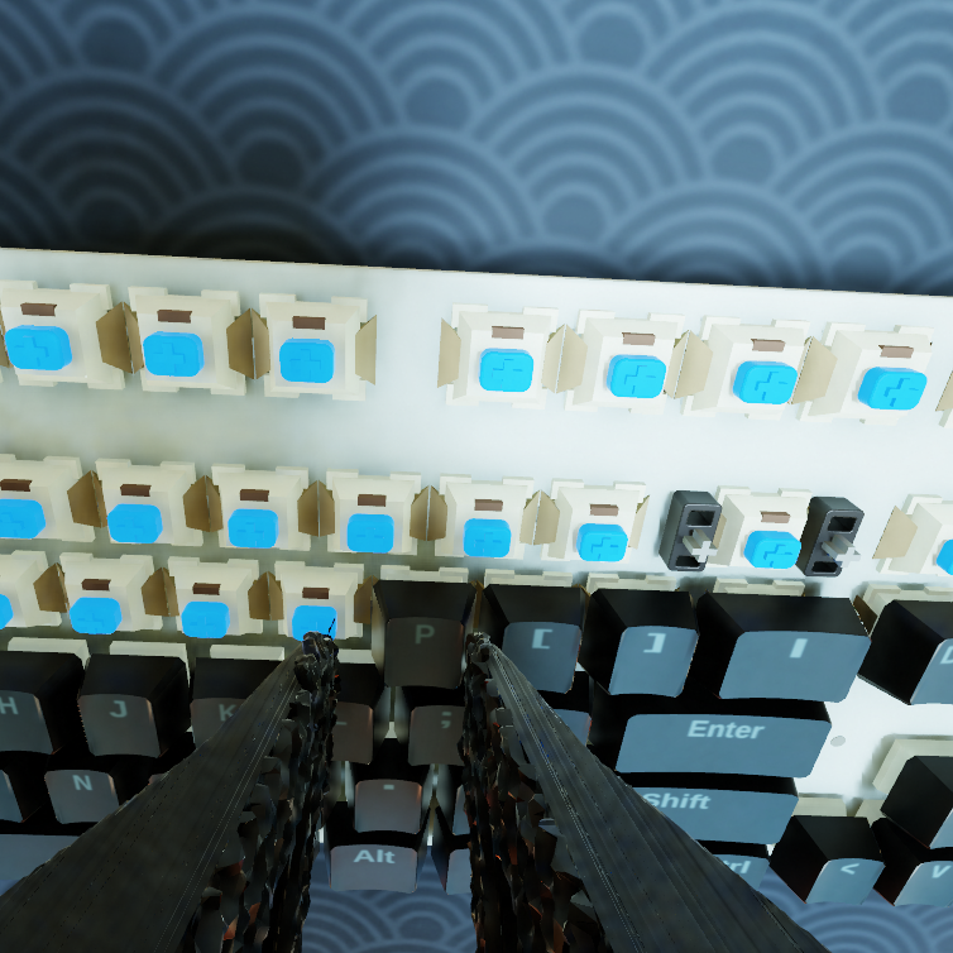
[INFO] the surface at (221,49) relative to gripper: 0.033 meters left, 0.090 meters up, 0.062 meters forward
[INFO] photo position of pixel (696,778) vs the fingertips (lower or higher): lower
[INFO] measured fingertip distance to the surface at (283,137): 0.099 meters
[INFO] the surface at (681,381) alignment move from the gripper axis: 0.044 meters right, 0.041 meters up
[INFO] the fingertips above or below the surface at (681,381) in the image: below
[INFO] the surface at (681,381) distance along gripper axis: 0.019 meters
